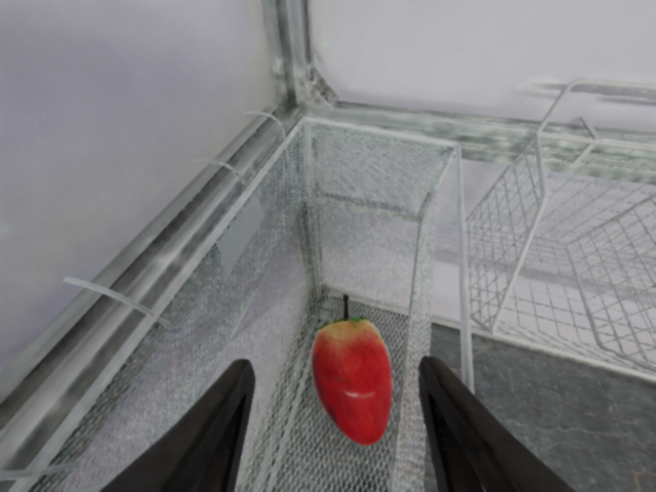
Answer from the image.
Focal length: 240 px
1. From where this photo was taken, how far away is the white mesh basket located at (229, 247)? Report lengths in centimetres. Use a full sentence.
The z-distance from the camera to the white mesh basket located at (229, 247) is 15.2 centimeters.
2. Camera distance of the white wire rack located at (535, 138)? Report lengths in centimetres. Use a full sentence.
The white wire rack located at (535, 138) sits 18.4 centimeters from the camera.
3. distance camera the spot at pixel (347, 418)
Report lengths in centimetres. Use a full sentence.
The picture puts the spot at pixel (347, 418) at a depth of 14.6 centimeters.
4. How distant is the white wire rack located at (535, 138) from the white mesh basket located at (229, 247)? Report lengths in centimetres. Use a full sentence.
The direct distance between the white mesh basket located at (229, 247) and the white wire rack located at (535, 138) works out to 23.5 centimeters.
